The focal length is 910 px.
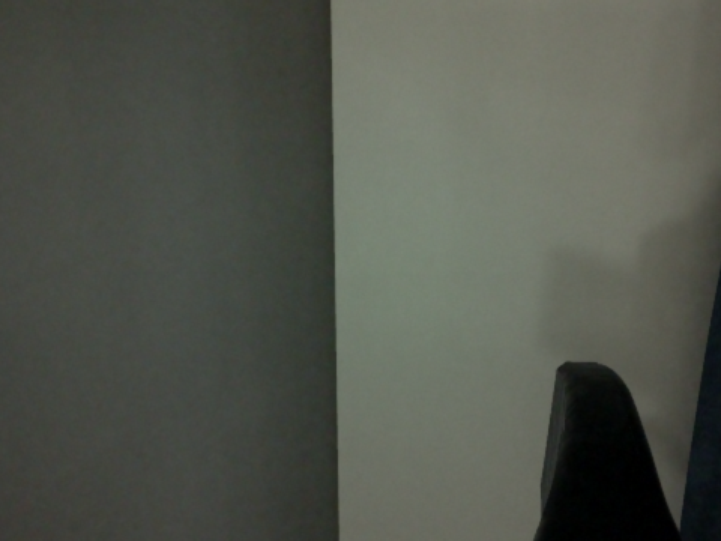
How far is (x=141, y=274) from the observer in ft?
0.73

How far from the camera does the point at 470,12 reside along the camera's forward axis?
16.0cm

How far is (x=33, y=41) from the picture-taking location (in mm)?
189

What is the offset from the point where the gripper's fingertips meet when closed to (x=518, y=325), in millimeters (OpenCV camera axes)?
(-18, -9, 62)

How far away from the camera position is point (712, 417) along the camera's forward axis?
0.14 metres

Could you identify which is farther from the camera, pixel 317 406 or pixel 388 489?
pixel 317 406

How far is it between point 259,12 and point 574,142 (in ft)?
0.39

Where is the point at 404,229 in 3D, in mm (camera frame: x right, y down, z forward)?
(9, -8, 183)

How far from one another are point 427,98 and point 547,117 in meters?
0.02

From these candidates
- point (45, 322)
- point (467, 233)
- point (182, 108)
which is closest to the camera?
point (467, 233)

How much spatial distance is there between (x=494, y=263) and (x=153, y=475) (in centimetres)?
11.6

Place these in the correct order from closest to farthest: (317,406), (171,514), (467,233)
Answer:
(467,233)
(171,514)
(317,406)

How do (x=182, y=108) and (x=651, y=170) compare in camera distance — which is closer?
(x=651, y=170)

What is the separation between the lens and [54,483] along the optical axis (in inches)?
8.36

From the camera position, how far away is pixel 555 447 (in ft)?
0.34

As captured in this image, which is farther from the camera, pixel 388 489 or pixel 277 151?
pixel 277 151

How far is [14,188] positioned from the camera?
19.1cm

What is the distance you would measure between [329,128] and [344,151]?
0.309ft

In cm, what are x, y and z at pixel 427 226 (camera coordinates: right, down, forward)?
(1.3, -0.9, 17.9)

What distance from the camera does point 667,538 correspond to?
7.0 centimetres

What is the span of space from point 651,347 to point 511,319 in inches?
1.08

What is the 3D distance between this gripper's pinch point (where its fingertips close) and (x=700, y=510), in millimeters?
34

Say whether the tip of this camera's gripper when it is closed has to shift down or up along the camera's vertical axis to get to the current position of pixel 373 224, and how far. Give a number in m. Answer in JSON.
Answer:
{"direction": "up", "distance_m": 0.029}

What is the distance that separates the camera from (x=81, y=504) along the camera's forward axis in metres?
0.22

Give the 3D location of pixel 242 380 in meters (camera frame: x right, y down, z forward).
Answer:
(-0.034, 0.032, 0.262)
